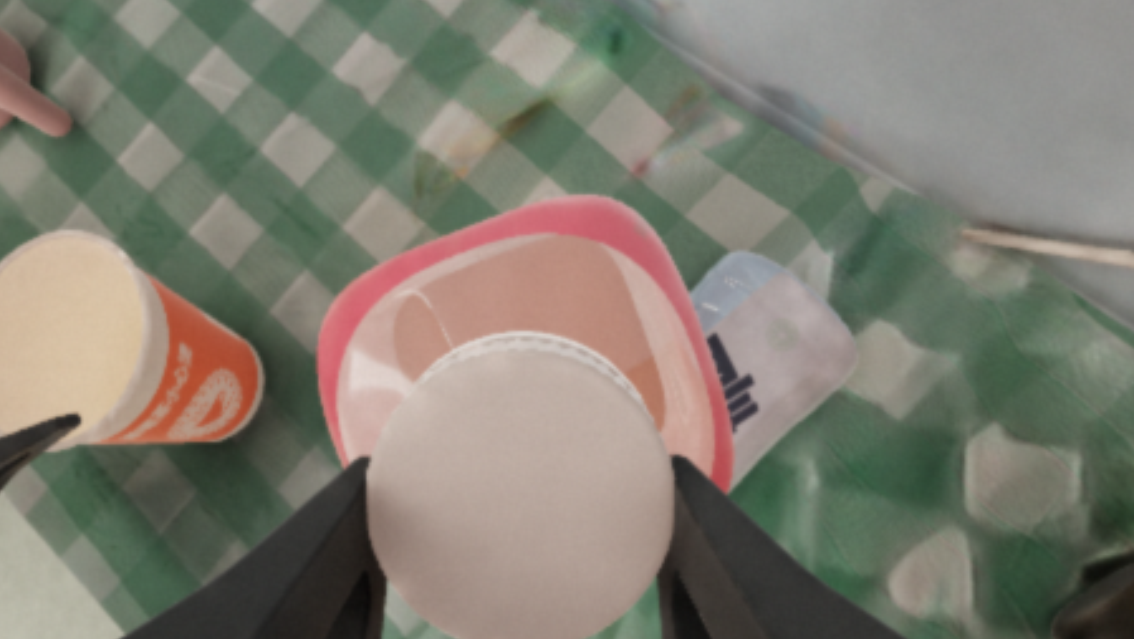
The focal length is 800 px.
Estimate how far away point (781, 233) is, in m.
0.38
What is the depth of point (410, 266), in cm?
14.8
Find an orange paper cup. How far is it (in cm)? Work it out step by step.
Location: (69, 296)
Endpoints: (104, 237), (117, 444)
Size in pixels = √((117 - 104)² + (444 - 237)²) = 207 px
Real size ≈ 8.7 cm
Distance from the camera = focal length · real size / size in pixels = 800 · 8.7 / 207 = 33.6 cm
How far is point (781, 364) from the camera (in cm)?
30.3
